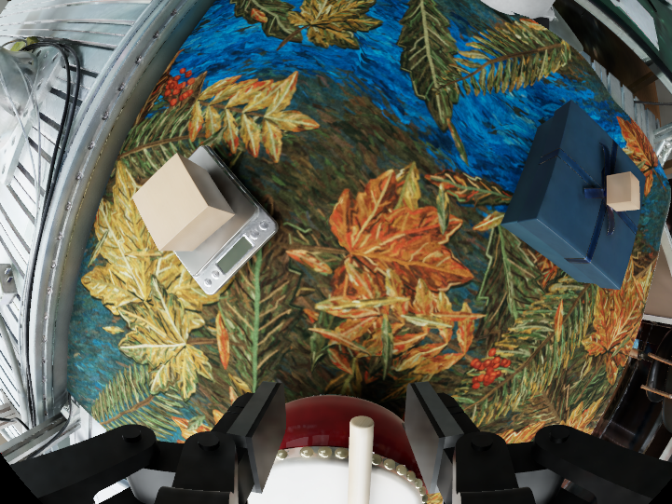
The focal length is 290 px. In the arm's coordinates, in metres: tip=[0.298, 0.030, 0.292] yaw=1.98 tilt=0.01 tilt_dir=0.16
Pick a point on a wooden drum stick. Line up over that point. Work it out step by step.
Wooden drum stick: at (363, 435)
Spot straight below the gripper: (345, 306)
Gap right in the image ~ 0.011 m
Gap up in the image ~ -0.059 m
Image right, in the arm's axes = (cos(yaw), sin(yaw)) = (cos(1.98), sin(1.98)) = (-0.398, 0.917)
Image up, in the arm's axes = (-sin(yaw), cos(yaw)) = (-0.917, -0.398)
Move = gap right * image right + gap up * image up = 0.011 * (-0.398, 0.917) + (-0.059) * (-0.917, -0.398) = (0.050, 0.034) m
New position = tip + move = (0.298, 0.030) + (0.050, 0.034) = (0.348, 0.064) m
Length of the move = sqrt(0.050**2 + 0.034**2) = 0.060 m
Already lined up (within 0.02 m)? 0.060 >= 0.02, so no
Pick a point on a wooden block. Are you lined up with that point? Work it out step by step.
Wooden block: at (186, 213)
Spot straight below the gripper: (345, 306)
Gap right in the image ~ -0.127 m
Gap up in the image ~ 0.082 m
Image right, in the arm's axes = (cos(yaw), sin(yaw)) = (cos(1.98), sin(1.98)) = (-0.398, 0.917)
Image up, in the arm's axes = (-sin(yaw), cos(yaw)) = (-0.917, -0.398)
Move = gap right * image right + gap up * image up = -0.127 * (-0.398, 0.917) + 0.082 * (-0.917, -0.398) = (-0.025, -0.149) m
New position = tip + move = (0.298, 0.030) + (-0.025, -0.149) = (0.273, -0.119) m
Length of the move = sqrt((-0.025)**2 + (-0.149)**2) = 0.151 m
Lined up (within 0.02 m)? 0.151 >= 0.02, so no
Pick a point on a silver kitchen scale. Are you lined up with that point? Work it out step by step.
Silver kitchen scale: at (229, 253)
Spot straight below the gripper: (345, 306)
Gap right in the image ~ -0.114 m
Gap up in the image ~ 0.051 m
Image right, in the arm's axes = (cos(yaw), sin(yaw)) = (cos(1.98), sin(1.98)) = (-0.398, 0.917)
Image up, in the arm's axes = (-sin(yaw), cos(yaw)) = (-0.917, -0.398)
Move = gap right * image right + gap up * image up = -0.114 * (-0.398, 0.917) + 0.051 * (-0.917, -0.398) = (-0.001, -0.125) m
New position = tip + move = (0.298, 0.030) + (-0.001, -0.125) = (0.297, -0.095) m
Length of the move = sqrt((-0.001)**2 + (-0.125)**2) = 0.125 m
Lined up (within 0.02 m)? 0.125 >= 0.02, so no
